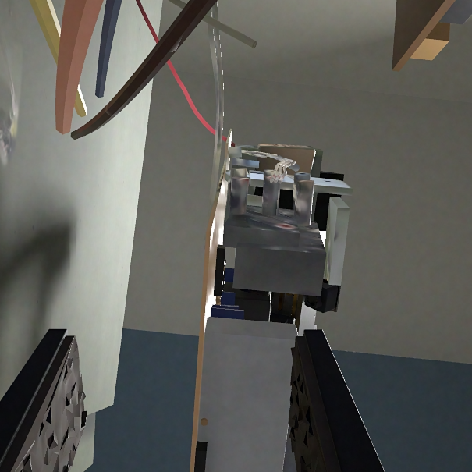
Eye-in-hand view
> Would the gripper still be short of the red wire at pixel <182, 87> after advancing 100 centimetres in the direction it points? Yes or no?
no
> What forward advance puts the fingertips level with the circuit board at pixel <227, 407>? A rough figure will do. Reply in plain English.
Something like 7 centimetres.
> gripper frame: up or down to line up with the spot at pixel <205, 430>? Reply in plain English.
It's down.
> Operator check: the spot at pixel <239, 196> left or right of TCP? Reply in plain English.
The spot at pixel <239, 196>? right.
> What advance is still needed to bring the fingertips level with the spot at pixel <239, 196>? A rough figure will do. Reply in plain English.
I'd say 15 centimetres.
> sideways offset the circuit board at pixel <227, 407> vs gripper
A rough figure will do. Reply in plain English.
1 centimetre to the right, more or less.
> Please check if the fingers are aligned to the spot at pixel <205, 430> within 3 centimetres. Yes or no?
no
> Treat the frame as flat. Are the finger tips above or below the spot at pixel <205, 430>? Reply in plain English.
The finger tips appear above the spot at pixel <205, 430> in the frame.
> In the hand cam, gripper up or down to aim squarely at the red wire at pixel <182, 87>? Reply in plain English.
Needs to go up.
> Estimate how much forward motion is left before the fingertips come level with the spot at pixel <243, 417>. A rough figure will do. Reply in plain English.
About 7 centimetres, forward only.
